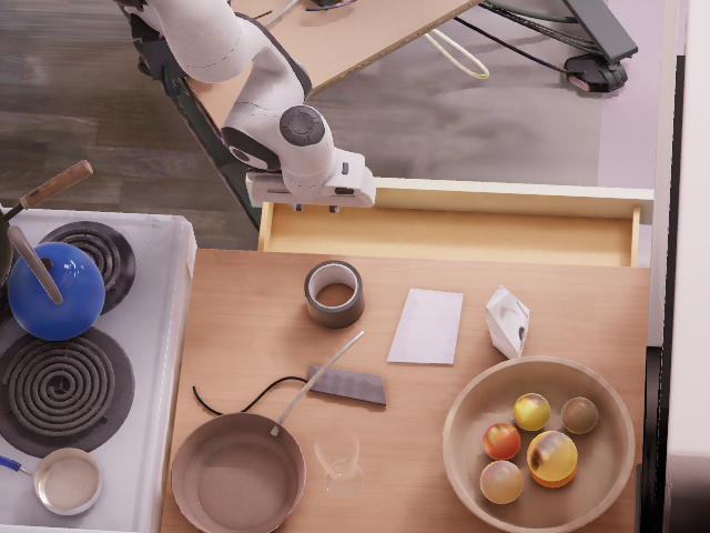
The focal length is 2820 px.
Q: How far is the white paper located at x=432, y=334 from where the picture was taken?
A: The distance from the camera to the white paper located at x=432, y=334 is 4.48m.
Q: Depth reading at the spot at pixel x=322, y=130?
A: The depth of the spot at pixel x=322, y=130 is 4.37m.
Q: Estimate the true distance between the peach located at x=496, y=483 and the white faceted block located at x=508, y=317.
A: Taking depth into account, the peach located at x=496, y=483 and the white faceted block located at x=508, y=317 are 0.28m apart.
Q: From the camera, how far is the black tape roll located at x=350, y=274?
A: The z-distance from the camera to the black tape roll located at x=350, y=274 is 4.48m.
